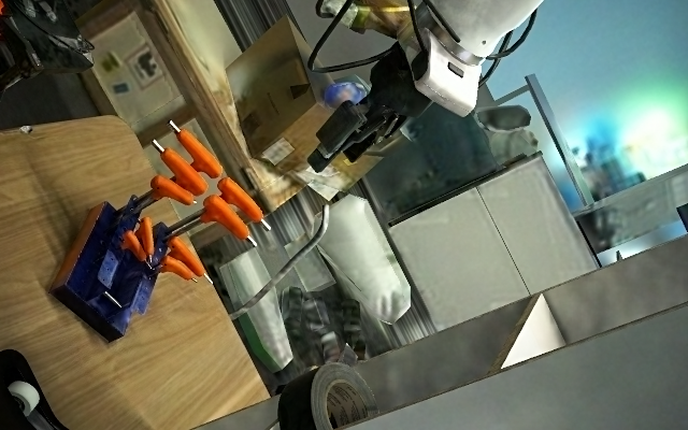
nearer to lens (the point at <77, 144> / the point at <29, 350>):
point at <29, 350>
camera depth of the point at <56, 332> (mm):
1062
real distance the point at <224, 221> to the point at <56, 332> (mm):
284
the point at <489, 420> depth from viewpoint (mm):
638
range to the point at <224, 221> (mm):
1166
